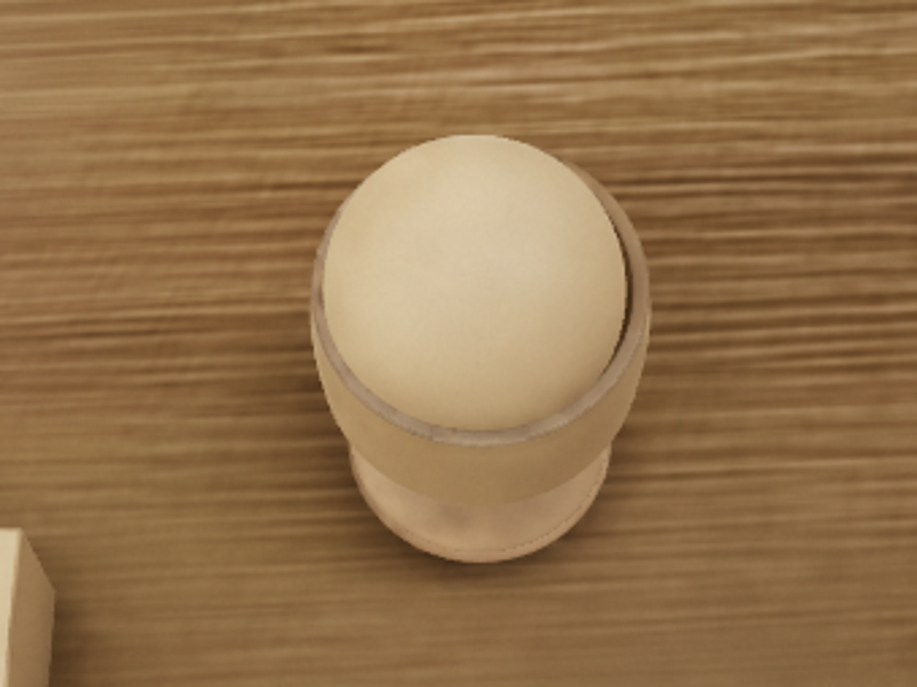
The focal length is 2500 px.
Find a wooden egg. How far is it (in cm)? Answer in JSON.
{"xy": [501, 288], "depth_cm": 32.5}
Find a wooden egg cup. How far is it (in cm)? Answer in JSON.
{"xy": [561, 469], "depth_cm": 34.9}
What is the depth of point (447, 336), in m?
0.326
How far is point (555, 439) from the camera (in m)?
0.338
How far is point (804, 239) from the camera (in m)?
0.412
